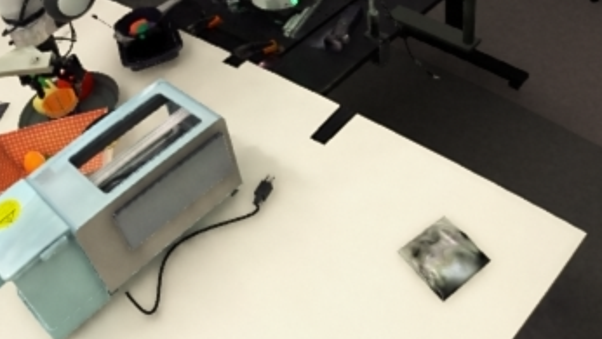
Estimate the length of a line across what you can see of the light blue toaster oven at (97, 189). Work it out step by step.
True size ≈ 24.6 cm
Edge pixels: (63, 149), (154, 257)
Apparent size = √((154 - 63)² + (257 - 149)²) = 141 px
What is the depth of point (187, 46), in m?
1.593
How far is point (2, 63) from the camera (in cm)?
119.6
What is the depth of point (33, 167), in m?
1.328
